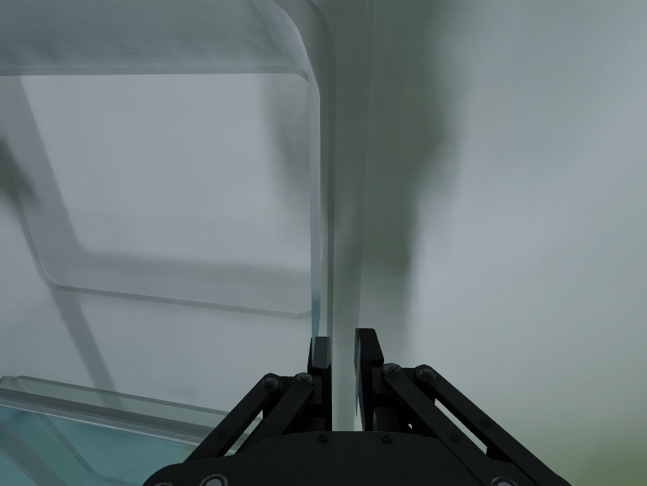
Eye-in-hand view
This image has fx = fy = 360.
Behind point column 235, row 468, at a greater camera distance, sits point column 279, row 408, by 21 mm.
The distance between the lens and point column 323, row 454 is 82 mm.
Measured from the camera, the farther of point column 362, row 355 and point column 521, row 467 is point column 362, row 355.
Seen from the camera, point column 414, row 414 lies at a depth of 94 mm.
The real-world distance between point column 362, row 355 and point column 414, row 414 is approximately 30 mm.
